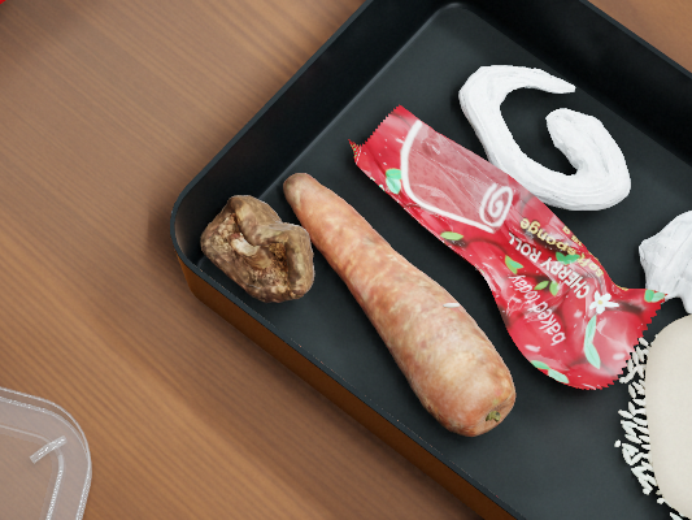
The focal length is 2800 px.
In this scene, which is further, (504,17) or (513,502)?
(504,17)

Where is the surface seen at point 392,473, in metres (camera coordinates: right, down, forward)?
(0.017, 0.079, 1.035)

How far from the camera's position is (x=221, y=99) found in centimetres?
110.4

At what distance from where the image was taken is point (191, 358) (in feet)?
3.46

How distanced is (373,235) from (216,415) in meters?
0.09

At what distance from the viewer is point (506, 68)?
1.09 m

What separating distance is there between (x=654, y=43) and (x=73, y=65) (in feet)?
0.76

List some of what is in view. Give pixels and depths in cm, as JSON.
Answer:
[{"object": "orange brown carrot", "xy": [423, 332], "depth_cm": 102.4}, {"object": "red wrapper", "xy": [558, 336], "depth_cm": 104.2}, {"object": "white crumpled tissue", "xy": [587, 154], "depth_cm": 106.8}]

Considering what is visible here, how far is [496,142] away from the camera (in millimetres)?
1073

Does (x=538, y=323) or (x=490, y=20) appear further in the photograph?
(x=490, y=20)

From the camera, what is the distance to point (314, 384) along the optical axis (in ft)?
3.40

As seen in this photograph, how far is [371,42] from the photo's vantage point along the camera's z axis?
3.581 ft

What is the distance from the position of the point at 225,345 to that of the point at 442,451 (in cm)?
9.2

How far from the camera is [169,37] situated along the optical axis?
1.12 meters

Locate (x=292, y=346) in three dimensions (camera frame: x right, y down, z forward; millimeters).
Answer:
(-19, 31, 1009)

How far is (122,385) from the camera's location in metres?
1.05

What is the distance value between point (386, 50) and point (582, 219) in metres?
0.10

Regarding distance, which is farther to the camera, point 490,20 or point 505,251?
point 490,20
